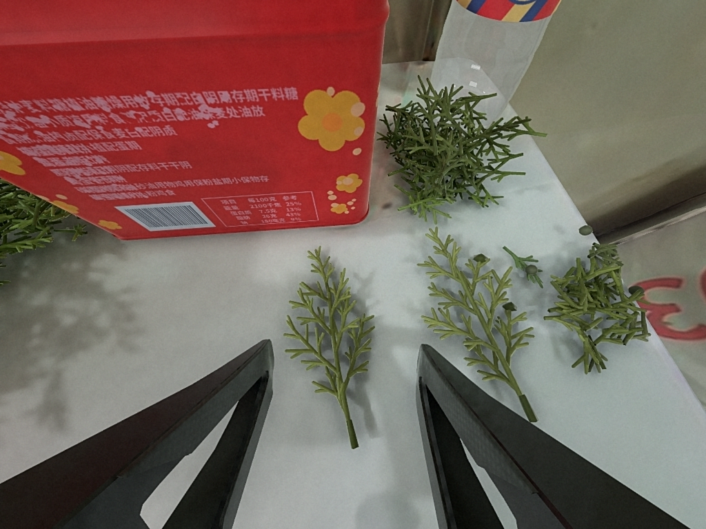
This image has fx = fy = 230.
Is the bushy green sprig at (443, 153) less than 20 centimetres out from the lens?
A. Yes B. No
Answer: A
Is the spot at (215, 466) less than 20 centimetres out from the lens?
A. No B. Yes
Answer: B
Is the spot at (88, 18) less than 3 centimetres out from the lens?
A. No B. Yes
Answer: A
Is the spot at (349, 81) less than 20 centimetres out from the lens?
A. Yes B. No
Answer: A
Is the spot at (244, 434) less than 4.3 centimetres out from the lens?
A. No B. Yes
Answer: A
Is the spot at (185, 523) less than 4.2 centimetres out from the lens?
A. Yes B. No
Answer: B
